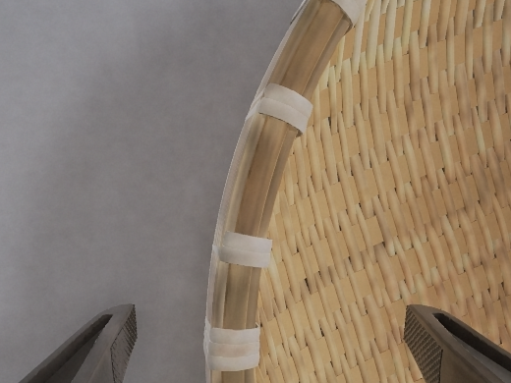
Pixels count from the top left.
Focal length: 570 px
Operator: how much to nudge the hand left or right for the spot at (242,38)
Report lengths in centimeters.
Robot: 0.7 left
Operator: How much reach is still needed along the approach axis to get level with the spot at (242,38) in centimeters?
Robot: 7.4
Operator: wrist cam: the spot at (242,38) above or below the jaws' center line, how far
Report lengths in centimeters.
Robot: 6.8 up
